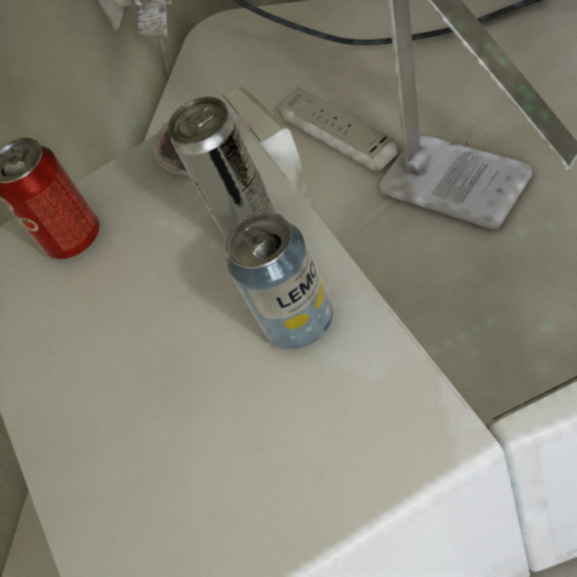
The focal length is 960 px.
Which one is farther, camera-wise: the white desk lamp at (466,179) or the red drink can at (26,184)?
The white desk lamp is deeper.
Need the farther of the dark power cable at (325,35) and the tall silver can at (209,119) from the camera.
The dark power cable lies farther out.
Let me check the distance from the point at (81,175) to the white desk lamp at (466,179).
Approximately 53.7cm.
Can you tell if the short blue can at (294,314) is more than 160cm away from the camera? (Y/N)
N
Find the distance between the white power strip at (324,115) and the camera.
Somewhere near 139.4cm.
